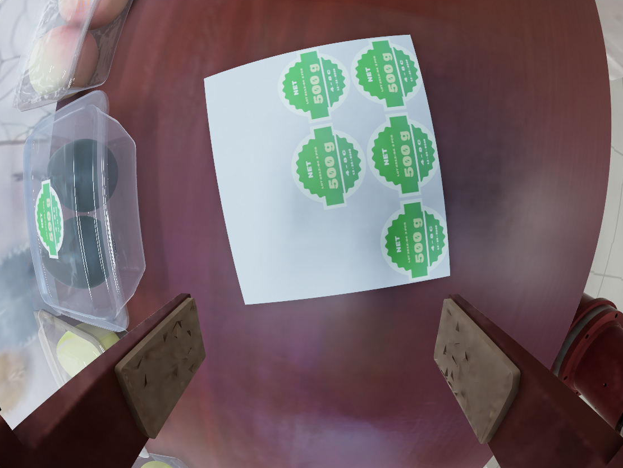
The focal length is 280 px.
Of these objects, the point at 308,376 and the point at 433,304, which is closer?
the point at 433,304

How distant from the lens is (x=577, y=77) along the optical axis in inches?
5.40

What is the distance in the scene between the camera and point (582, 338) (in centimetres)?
19.8

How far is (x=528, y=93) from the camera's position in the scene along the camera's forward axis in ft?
0.50

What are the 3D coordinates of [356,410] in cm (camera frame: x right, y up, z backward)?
(4.0, -16.4, -22.1)

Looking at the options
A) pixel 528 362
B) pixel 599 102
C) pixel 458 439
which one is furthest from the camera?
pixel 458 439

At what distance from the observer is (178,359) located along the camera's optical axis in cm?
6.5

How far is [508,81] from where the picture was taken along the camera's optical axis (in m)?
0.15

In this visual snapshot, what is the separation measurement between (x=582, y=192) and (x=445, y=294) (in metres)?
0.16

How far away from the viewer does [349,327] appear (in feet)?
0.67

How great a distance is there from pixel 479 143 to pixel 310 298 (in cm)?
16.9

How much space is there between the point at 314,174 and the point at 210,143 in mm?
84

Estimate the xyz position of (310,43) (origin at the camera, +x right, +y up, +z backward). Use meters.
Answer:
(-0.003, 0.138, -0.171)

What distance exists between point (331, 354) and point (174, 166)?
19.8 cm

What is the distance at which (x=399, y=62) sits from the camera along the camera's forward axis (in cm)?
16.3

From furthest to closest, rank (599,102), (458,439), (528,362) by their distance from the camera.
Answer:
1. (458,439)
2. (599,102)
3. (528,362)

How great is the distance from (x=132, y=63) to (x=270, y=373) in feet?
1.03

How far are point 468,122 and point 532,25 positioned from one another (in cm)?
13.0

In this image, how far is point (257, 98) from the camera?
0.595ft

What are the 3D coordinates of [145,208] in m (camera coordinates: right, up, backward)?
(-0.144, 0.022, -0.212)

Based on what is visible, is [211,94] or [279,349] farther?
[279,349]

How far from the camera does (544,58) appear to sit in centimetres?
14.1

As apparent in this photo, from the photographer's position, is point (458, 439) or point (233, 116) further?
point (458, 439)
